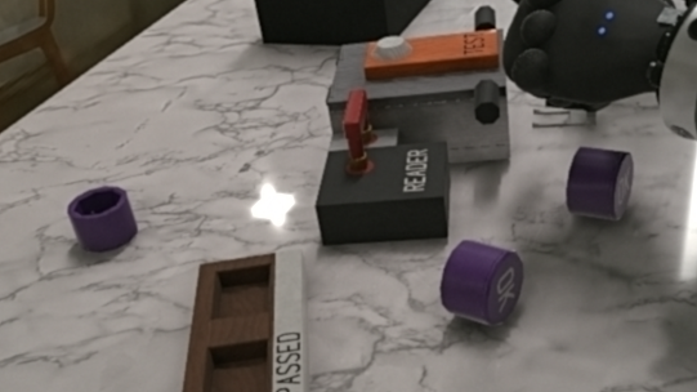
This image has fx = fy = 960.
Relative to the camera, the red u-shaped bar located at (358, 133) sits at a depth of 25.6 in.
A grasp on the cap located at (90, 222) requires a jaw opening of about 1.7 in.
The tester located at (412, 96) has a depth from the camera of 27.2 in.
